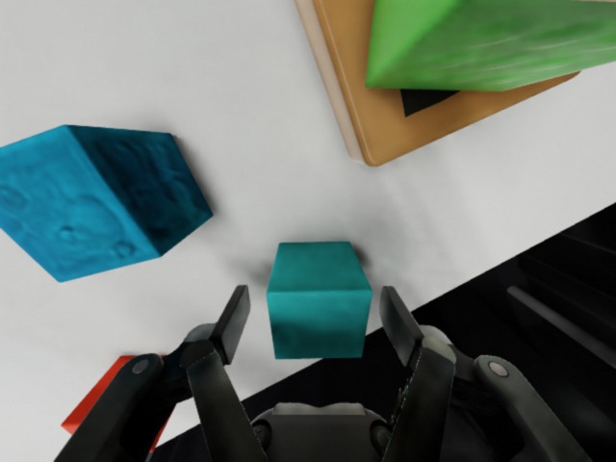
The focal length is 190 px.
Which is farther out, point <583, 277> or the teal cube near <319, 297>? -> point <583, 277>
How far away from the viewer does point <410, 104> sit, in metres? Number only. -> 0.075
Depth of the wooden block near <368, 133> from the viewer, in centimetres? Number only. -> 7.9
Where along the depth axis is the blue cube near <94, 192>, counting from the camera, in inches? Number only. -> 2.8
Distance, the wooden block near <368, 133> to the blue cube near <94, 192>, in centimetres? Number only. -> 10.8
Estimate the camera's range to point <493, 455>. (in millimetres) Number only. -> 68
